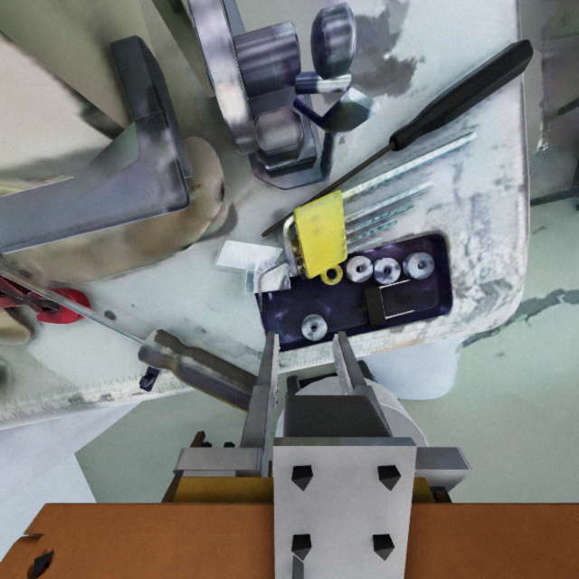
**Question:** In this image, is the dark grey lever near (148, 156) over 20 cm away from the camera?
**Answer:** No.

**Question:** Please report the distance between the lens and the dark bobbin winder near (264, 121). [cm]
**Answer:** 12.7 cm.

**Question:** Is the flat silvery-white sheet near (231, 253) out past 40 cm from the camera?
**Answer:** No.

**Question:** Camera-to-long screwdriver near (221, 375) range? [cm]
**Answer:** 16.1 cm.

